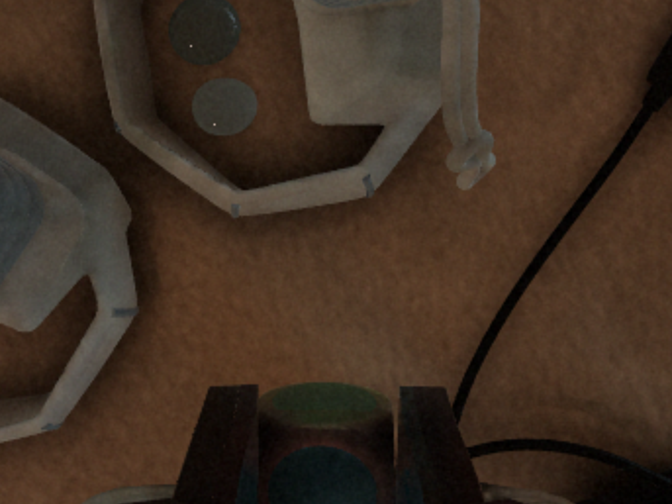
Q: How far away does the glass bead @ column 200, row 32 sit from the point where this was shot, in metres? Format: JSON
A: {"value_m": 0.268}
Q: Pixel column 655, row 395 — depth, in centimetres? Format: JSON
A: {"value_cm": 28.4}
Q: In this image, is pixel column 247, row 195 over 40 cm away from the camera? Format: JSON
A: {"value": false}
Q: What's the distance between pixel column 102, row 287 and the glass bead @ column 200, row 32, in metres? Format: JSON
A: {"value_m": 0.075}
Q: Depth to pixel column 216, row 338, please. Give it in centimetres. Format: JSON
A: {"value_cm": 27.4}
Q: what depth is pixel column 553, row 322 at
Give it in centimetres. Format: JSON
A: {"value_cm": 28.3}
